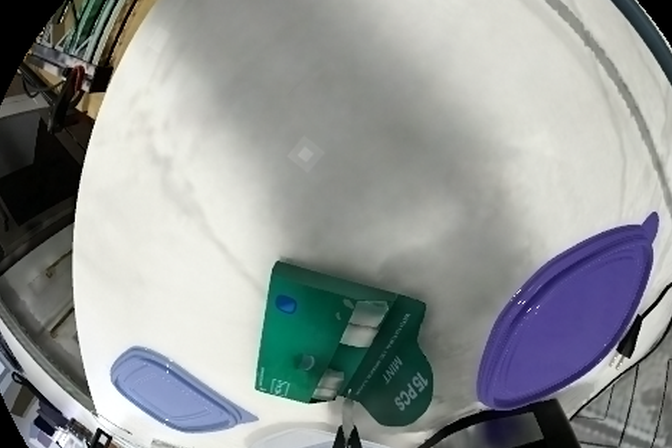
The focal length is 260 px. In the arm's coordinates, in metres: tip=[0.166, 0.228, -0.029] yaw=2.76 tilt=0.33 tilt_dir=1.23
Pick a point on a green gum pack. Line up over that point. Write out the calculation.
Green gum pack: pixel (350, 332)
Spot straight below the gripper: (347, 376)
Error right in the image: about 0.002 m
Error up in the image: about 0.051 m
Image right, in the arm's axes = (cos(yaw), sin(yaw)) = (cos(2.76), sin(2.76)) = (-0.928, 0.372)
Image up, in the arm's axes = (-sin(yaw), cos(yaw)) = (-0.372, -0.928)
Move = error right * image right + error up * image up = 0.002 * (-0.928, 0.372) + 0.051 * (-0.372, -0.928) = (-0.021, -0.047) m
Goal = tip + move = (0.166, 0.228) + (-0.021, -0.047) = (0.145, 0.181) m
Distance to move = sqrt((-0.021)^2 + (-0.047)^2) = 0.051 m
Already lined up (within 0.02 m)? 0.051 >= 0.02, so no
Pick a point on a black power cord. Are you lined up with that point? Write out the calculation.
Black power cord: pixel (629, 340)
Spot straight below the gripper: (347, 376)
Error right in the image: about 0.285 m
Error up in the image: about -0.016 m, after correcting for the viewing angle (in raw pixels, the point is above the landing spot)
Image right, in the arm's axes = (cos(yaw), sin(yaw)) = (cos(2.76), sin(2.76)) = (-0.928, 0.372)
Image up, in the arm's axes = (-sin(yaw), cos(yaw)) = (-0.372, -0.928)
Move = error right * image right + error up * image up = 0.285 * (-0.928, 0.372) + (-0.016) * (-0.372, -0.928) = (-0.259, 0.121) m
Goal = tip + move = (0.166, 0.228) + (-0.259, 0.121) = (-0.093, 0.349) m
Distance to move = sqrt((-0.259)^2 + 0.121^2) = 0.286 m
Lined up (within 0.02 m)? 0.286 >= 0.02, so no
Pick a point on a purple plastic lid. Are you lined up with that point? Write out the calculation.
Purple plastic lid: pixel (590, 306)
Spot straight below the gripper: (347, 376)
Error right in the image: about 0.167 m
Error up in the image: about 0.041 m
Image right, in the arm's axes = (cos(yaw), sin(yaw)) = (cos(2.76), sin(2.76)) = (-0.928, 0.372)
Image up, in the arm's axes = (-sin(yaw), cos(yaw)) = (-0.372, -0.928)
Move = error right * image right + error up * image up = 0.167 * (-0.928, 0.372) + 0.041 * (-0.372, -0.928) = (-0.170, 0.024) m
Goal = tip + move = (0.166, 0.228) + (-0.170, 0.024) = (-0.004, 0.252) m
Distance to move = sqrt((-0.170)^2 + 0.024^2) = 0.172 m
Lined up (within 0.02 m)? 0.172 >= 0.02, so no
